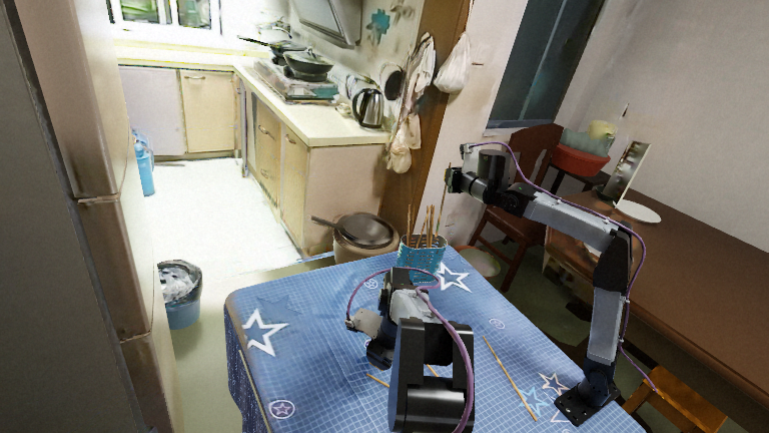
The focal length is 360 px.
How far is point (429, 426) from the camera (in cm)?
40.5
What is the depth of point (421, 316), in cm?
48.6
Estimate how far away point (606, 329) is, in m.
0.81
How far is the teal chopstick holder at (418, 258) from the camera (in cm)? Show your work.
Physical size ≈ 14.5 cm
Edges: (399, 246), (442, 256)
Size in the image = √((442 − 399)² + (256 − 246)²) = 44 px
Depth = focal length × physical size / size in the image = 360 × 14.5 / 44 = 118.6 cm
